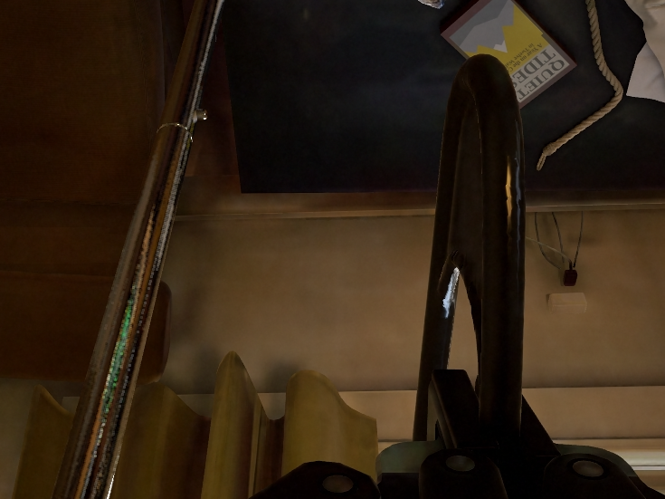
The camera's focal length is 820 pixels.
1. Is the metallic clothes rack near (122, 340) less than 200 millimetres from where the fingers end?
no
